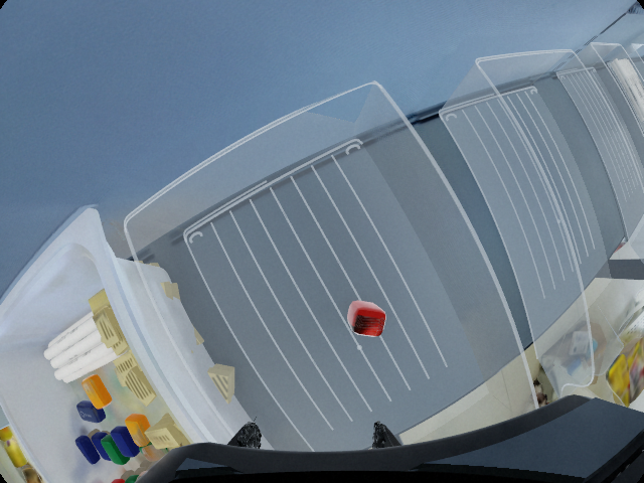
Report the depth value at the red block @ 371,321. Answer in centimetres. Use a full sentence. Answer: Seen from the camera, the red block @ 371,321 lies at a depth of 18.1 centimetres.
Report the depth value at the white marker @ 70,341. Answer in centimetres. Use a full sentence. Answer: Seen from the camera, the white marker @ 70,341 lies at a depth of 18.9 centimetres.
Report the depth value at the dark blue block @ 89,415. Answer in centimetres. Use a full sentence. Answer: Seen from the camera, the dark blue block @ 89,415 lies at a depth of 18.7 centimetres.
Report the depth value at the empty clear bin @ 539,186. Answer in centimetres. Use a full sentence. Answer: Seen from the camera, the empty clear bin @ 539,186 lies at a depth of 15.1 centimetres.
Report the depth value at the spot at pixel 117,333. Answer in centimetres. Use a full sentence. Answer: Seen from the camera, the spot at pixel 117,333 lies at a depth of 17.8 centimetres.
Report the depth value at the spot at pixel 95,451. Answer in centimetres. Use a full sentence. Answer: Seen from the camera, the spot at pixel 95,451 lies at a depth of 17.4 centimetres.
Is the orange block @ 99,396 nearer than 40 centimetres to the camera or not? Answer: yes
